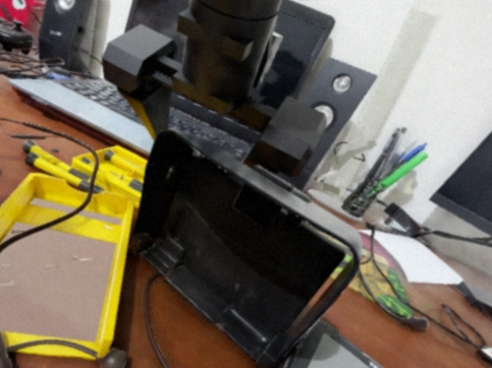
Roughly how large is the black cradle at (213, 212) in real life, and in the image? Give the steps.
Physical span: about 13.8 cm
Edge pixels: (149, 153), (323, 314)
Span in pixels = sqrt((323 - 149)^2 + (314 - 153)^2) = 237 px
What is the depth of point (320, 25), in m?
0.457
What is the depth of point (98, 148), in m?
0.361
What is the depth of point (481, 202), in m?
0.425
